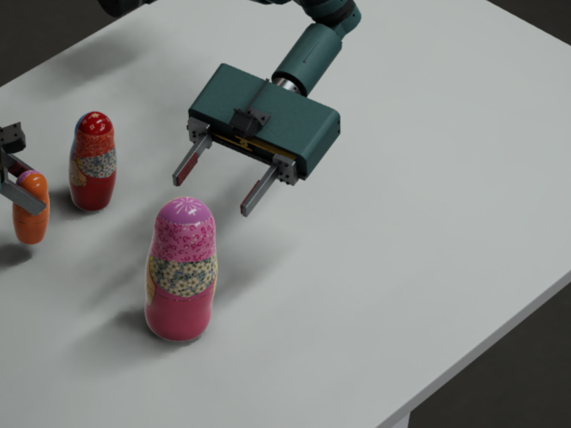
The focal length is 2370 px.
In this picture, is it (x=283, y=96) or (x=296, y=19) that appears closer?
(x=283, y=96)

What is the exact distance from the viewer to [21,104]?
2908mm

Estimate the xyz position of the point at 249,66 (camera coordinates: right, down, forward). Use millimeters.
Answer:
(-45, -187, 3009)

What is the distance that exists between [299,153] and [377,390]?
0.27 metres

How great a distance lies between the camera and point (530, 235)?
2805mm

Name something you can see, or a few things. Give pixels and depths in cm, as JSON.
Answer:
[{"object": "large pink doll", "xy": [176, 271], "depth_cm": 254.0}, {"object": "orange doll", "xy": [27, 237], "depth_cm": 266.7}]

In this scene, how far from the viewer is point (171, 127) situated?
2.90 meters

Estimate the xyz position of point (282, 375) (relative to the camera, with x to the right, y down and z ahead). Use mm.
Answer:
(-3, 176, 2586)

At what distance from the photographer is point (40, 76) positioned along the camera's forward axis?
2.95 meters

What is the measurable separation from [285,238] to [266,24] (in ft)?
1.39

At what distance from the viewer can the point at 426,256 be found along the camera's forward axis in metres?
2.76

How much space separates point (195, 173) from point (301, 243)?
0.563 ft

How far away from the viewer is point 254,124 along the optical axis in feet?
8.47

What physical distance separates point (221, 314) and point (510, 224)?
15.31 inches

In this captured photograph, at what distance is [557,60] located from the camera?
3.08 m

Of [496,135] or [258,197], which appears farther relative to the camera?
[496,135]

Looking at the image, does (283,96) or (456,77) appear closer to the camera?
(283,96)

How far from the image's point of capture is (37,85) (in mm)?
2940
